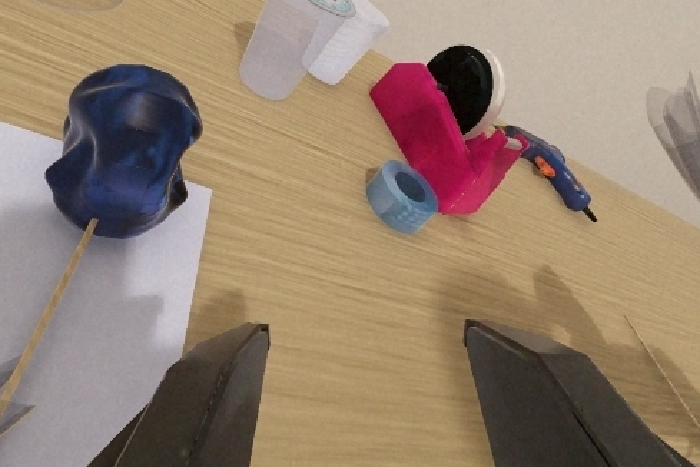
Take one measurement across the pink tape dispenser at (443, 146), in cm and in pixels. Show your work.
Real size: about 17.0 cm
Opposite edges: (370, 91), (496, 186)
Size in pixels = sqrt((496 - 370)^2 + (186 - 91)^2) = 158 px
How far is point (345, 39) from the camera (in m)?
0.415
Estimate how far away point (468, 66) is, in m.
0.410
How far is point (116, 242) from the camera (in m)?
0.214
